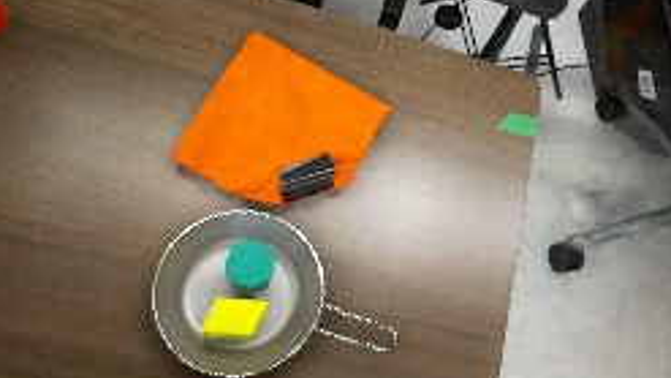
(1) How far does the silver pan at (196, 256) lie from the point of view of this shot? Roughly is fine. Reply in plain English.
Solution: Roughly 59 centimeters.
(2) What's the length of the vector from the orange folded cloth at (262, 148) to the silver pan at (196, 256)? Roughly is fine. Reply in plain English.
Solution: Estimated: 11 centimeters.
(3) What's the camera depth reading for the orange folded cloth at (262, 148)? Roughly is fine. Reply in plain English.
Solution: 61 centimeters, roughly.
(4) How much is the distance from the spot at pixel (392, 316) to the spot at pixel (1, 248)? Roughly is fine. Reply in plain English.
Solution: I get 32 centimeters.
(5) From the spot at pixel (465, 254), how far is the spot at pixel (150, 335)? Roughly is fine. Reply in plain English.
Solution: 28 centimeters
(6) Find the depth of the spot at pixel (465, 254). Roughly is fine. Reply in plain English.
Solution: Its depth is about 62 centimeters.
